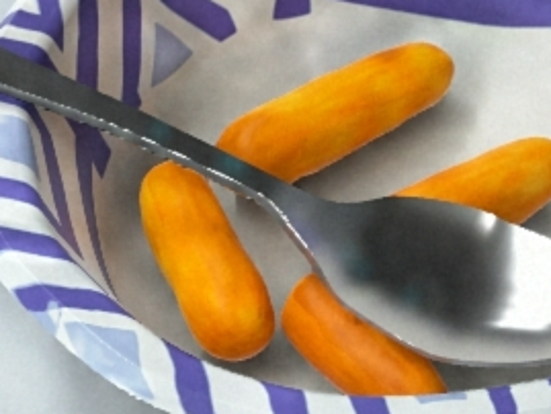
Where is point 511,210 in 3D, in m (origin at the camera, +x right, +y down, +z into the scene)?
(0.041, 0.001, 0.658)

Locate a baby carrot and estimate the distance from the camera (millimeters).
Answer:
[234,283], 635 millimeters

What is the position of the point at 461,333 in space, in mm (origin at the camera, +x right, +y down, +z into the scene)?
(31, 21, 634)

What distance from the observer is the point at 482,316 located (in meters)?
0.638

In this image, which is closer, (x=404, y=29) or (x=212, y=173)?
(x=212, y=173)

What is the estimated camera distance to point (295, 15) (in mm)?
693

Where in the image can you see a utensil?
(531, 306)

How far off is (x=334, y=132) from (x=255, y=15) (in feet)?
0.114

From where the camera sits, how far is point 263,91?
0.689m

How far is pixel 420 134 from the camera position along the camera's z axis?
68.5 centimetres

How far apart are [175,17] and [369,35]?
40 mm

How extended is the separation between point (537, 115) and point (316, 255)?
0.073 meters

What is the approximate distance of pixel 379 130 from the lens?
2.212 feet

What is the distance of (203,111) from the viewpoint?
2.243 ft

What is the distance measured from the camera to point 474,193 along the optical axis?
654 millimetres

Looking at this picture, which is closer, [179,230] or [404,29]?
[179,230]

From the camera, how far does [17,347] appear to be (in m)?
0.646
